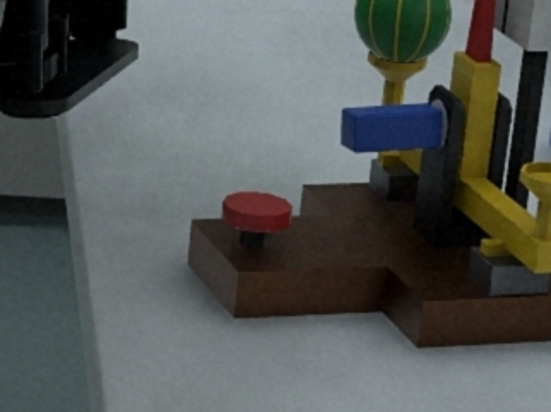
Between the beam at <509, 217> and the spot at <28, 296>, the lens is nearest to the beam at <509, 217>.
The depth at the balance at <373, 265> is 1.025 m.
The depth of the spot at <394, 94> is 1.111 m.
From where the picture was taken, the spot at <343, 93> is about 1.295 m away.
Measured from the camera, the spot at <171, 323> is 1.002 m away.
Judging by eye, the spot at <408, 16> is 1.084 m from the camera.
The distance between the camera and the spot at <137, 200> comes out to 1.124 m.
From the viewpoint of this photo, the spot at <522, 385> is 0.981 m away.
